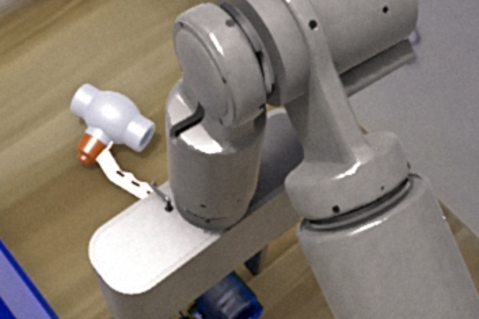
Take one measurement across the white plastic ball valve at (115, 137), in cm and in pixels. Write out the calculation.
Actual span: about 5.7 cm
Endpoints: (100, 162), (135, 107)
Span in pixels = sqrt((135 - 100)^2 + (162 - 107)^2) = 65 px
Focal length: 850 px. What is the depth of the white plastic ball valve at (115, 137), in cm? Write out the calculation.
Depth = focal length * actual span / span in pixels = 850 * 5.7 / 65 = 74.5 cm
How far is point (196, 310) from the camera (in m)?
0.673
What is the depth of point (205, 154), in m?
0.418
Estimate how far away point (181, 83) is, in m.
0.430
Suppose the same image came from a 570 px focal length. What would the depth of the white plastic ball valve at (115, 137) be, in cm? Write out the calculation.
Depth = focal length * actual span / span in pixels = 570 * 5.7 / 65 = 50.0 cm
